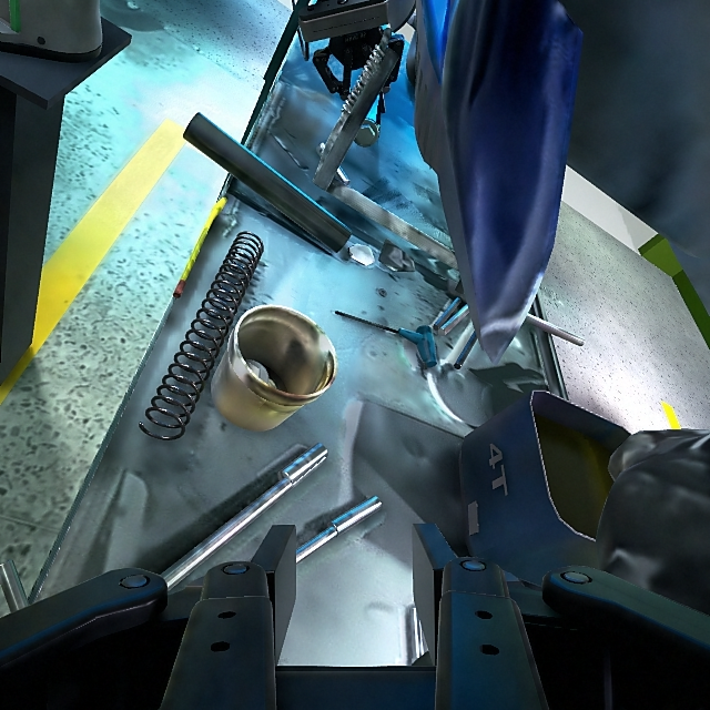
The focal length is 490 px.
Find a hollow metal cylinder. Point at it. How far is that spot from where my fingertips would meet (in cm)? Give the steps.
Where the fingertips would meet: pixel (354, 557), depth ~ 14.3 cm
Hollow metal cylinder: pixel (262, 406), depth ~ 40.5 cm
Forward = object depth - fingertip depth = 40.5 - 14.3 = 26.2 cm
Right of the fingertips ~ -7.6 cm
Down from the fingertips ~ -1.7 cm
Distance = sqrt(forward**2 + right**2 + down**2) = sqrt(26.2**2 + (-7.6)**2 + (-1.7)**2) = 27.3 cm
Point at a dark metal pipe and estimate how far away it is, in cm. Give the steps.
Pixel: (270, 190)
Edge pixels: (188, 123), (347, 242)
Size in pixels = sqrt((347 - 188)**2 + (242 - 123)**2) = 199 px
Real size ~ 22.8 cm
Distance = focal length * real size / size in pixels = 490 * 22.8 / 199 = 56.1 cm
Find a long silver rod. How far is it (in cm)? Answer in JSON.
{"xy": [274, 493], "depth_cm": 40.8}
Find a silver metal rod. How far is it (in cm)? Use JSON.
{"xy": [368, 504], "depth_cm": 45.1}
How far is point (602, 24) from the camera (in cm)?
33.8
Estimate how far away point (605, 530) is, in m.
0.167
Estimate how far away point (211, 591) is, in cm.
8.7
